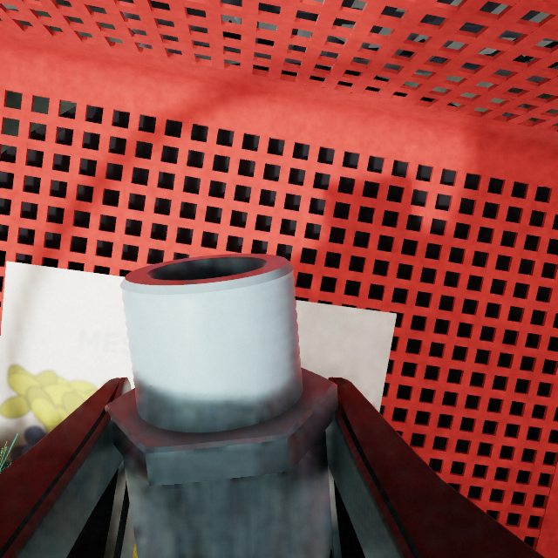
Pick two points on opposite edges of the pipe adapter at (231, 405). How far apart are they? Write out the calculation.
True size ≈ 3.5 cm
Opposite edges: (105, 405), (338, 405)
Size in pixels = 338 - 105 = 233 px
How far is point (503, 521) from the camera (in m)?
0.193
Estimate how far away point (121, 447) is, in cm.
7.7
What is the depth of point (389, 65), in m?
0.266
